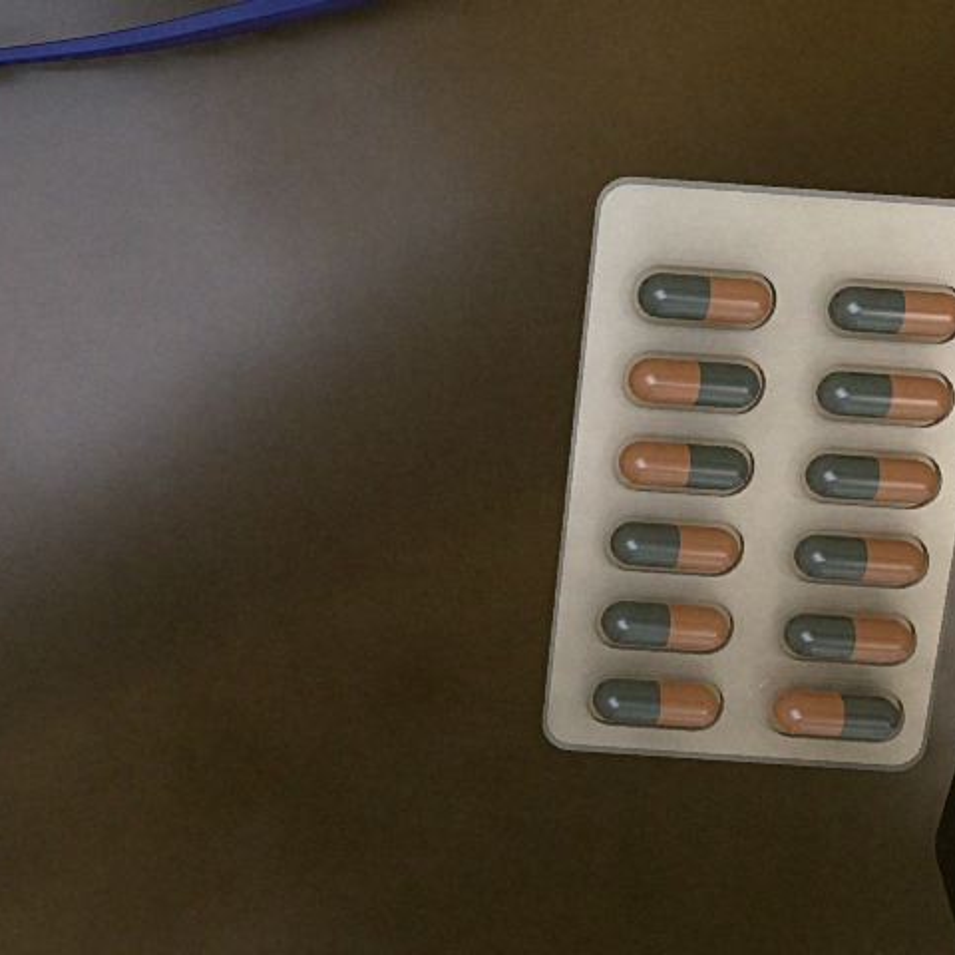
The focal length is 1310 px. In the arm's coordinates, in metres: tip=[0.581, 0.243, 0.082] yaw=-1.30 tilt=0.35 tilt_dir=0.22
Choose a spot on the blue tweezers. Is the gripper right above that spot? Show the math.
Blue tweezers: pixel (160, 36)
Going straight down, the gripper lands at: (343, 548)
Offset right in the image ≈ -0.023 m
Offset up in the image ≈ 0.072 m
Image right, in the arm's axes = (cos(yaw), sin(yaw)) = (cos(-1.30), sin(-1.30)) = (0.267, -0.964)
Image up, in the arm's axes = (-sin(yaw), cos(yaw)) = (0.964, 0.267)
Move = offset right × image right + offset up × image up = -0.023 × (0.267, -0.964) + 0.072 × (0.964, 0.267) = (0.063, 0.041) m
Goal = tip + move = (0.581, 0.243) + (0.063, 0.041) = (0.644, 0.284) m
Distance to move = √(0.063² + 0.041²) = 0.075 m
Lined up (within 0.02 m)? 0.075 ≥ 0.02, so no
